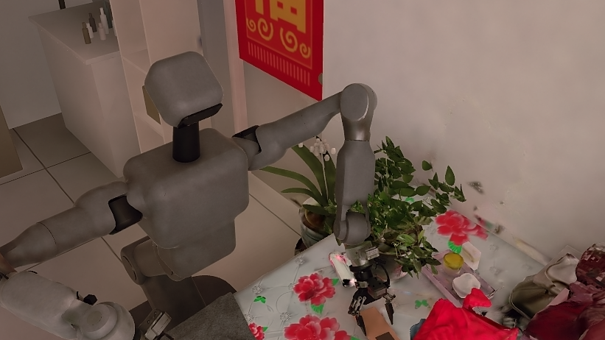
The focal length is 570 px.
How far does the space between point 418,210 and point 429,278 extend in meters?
0.273

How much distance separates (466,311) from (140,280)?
1252 millimetres

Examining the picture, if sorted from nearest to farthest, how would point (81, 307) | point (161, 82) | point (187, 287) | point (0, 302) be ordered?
point (81, 307), point (0, 302), point (161, 82), point (187, 287)

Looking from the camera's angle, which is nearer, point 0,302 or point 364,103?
point 0,302

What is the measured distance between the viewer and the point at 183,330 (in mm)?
1601

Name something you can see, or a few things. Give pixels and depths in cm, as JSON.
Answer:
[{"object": "light orange slab", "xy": [387, 336], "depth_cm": 157.1}, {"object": "leafy plant", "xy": [395, 243], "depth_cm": 171.1}]

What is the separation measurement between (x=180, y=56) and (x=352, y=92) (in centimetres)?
45.6

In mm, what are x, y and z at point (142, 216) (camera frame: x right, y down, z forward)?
(-405, 119, 1459)

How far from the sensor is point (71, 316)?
1.031 meters

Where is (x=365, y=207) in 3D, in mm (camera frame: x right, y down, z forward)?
(175, 104, 1572)

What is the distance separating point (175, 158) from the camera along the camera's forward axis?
1.500m

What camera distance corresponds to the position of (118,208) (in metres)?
1.405

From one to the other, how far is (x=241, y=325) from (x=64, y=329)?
626mm

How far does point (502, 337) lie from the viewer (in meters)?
1.178

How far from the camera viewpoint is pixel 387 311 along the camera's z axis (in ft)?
5.286

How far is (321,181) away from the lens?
2.243 meters

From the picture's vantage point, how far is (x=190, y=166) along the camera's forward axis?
1.483 meters

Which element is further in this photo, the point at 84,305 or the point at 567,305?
the point at 567,305
